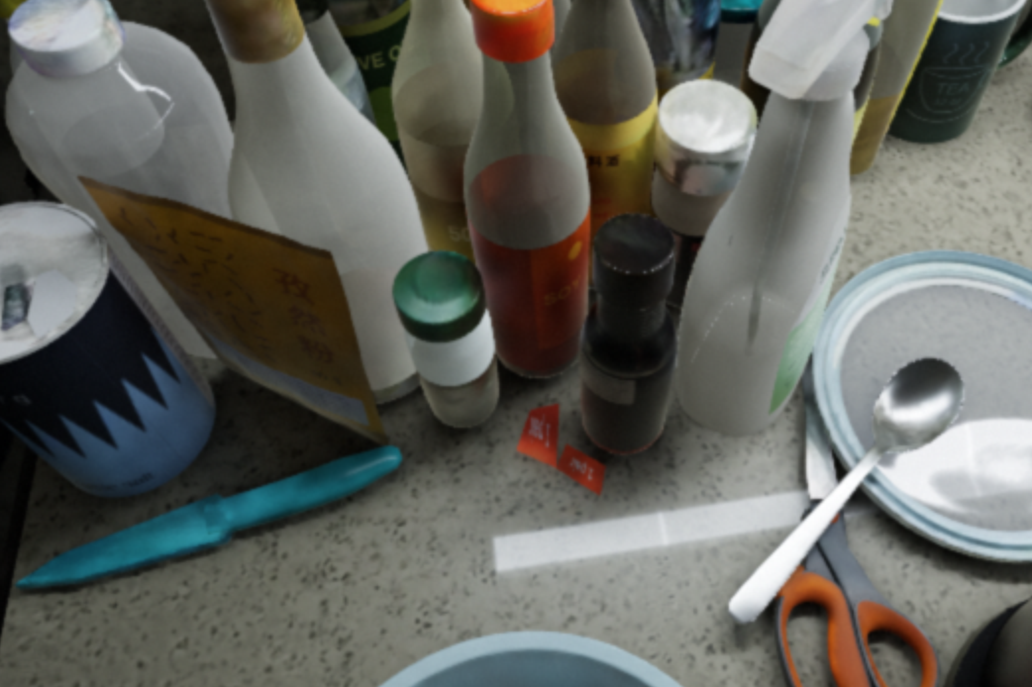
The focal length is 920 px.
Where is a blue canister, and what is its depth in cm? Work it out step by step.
Pixel: (4, 319)
Edge pixels: (1, 423), (126, 270)
Span in the image = √((126 - 1)² + (423 - 270)²) = 198 px
Physical span ≈ 8.5 cm
Distance = focal length × physical span / span in the image = 920 × 8.5 / 198 = 39.5 cm
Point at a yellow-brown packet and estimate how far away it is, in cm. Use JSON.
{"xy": [266, 288], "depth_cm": 40.1}
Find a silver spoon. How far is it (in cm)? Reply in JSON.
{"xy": [900, 418], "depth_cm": 50.5}
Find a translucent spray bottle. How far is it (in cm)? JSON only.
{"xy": [731, 315], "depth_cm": 40.9}
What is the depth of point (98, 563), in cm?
44.6
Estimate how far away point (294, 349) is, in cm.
43.7
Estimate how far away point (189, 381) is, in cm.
47.0
